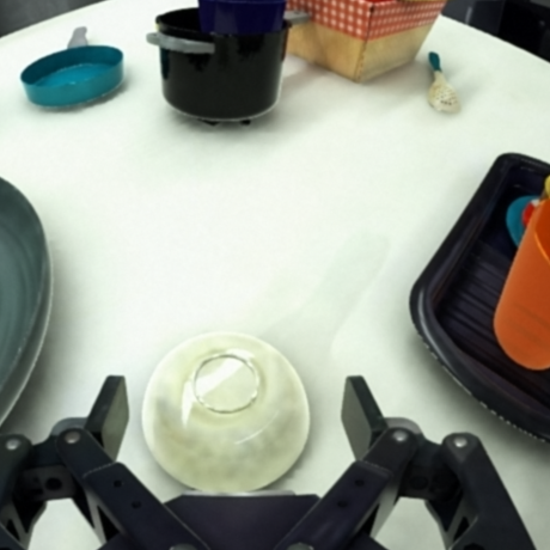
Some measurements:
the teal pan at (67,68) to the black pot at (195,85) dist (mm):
228
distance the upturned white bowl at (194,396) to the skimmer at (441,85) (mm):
434
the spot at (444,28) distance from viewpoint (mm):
640
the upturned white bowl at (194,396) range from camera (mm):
181
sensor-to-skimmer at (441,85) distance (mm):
451
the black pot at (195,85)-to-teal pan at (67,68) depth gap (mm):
114
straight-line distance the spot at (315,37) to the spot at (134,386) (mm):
404
